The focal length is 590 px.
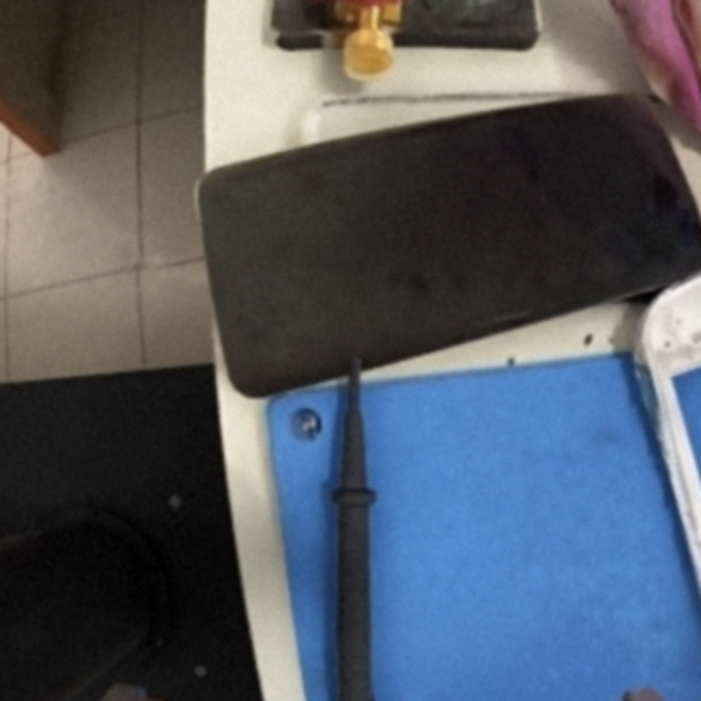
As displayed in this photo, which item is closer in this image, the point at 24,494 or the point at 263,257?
the point at 263,257

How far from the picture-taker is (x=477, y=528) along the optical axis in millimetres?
158

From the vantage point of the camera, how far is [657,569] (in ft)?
0.500

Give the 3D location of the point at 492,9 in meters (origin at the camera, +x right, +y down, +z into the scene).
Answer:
(0.046, -0.115, 0.172)

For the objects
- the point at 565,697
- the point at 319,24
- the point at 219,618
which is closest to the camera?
the point at 565,697

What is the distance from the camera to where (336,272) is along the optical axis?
0.165m

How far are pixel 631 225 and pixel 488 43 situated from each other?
3.08 inches

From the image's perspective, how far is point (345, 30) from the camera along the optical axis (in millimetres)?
171

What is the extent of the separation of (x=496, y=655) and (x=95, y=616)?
1.398ft

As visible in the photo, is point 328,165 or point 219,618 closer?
point 328,165

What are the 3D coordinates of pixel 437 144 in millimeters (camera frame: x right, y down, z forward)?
(25, -62, 168)

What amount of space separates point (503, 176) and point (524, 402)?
6.7 centimetres

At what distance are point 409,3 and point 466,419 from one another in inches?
5.01

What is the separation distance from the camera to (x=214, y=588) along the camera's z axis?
0.590 m

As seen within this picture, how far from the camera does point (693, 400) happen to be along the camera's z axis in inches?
6.24

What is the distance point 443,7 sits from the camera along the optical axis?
17.3 centimetres

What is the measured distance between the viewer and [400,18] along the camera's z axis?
6.50 inches
